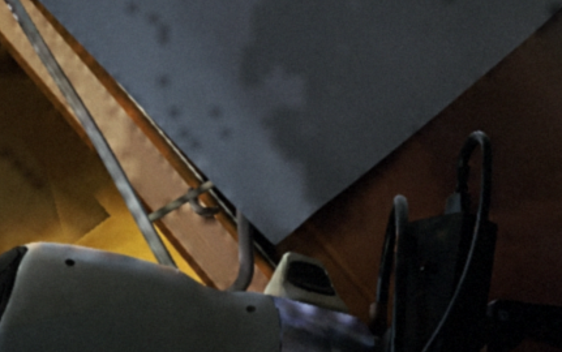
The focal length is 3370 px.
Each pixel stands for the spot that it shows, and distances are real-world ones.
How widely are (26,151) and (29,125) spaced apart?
17 millimetres

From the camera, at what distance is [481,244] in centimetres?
143.1

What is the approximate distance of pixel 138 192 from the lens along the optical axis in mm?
1722

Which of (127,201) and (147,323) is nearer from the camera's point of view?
(147,323)

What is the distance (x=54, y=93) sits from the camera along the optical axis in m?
1.740

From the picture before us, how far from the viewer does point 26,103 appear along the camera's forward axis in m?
2.123

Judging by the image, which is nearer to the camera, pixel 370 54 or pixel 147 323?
pixel 147 323

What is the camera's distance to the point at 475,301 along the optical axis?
4.765 feet

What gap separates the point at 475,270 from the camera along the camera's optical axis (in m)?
1.432

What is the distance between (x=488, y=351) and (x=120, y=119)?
268 millimetres

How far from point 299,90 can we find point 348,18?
4.6cm

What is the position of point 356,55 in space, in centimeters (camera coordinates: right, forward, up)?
(3.8, 167.5, 6.0)

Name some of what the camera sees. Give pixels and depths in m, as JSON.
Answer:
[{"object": "thin grey rod", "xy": [69, 90], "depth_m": 1.666}]

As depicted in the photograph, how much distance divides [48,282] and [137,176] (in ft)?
0.937

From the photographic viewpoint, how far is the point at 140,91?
166.8 cm

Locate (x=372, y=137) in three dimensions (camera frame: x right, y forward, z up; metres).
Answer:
(0.045, 1.661, 0.019)

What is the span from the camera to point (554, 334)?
158.8 cm
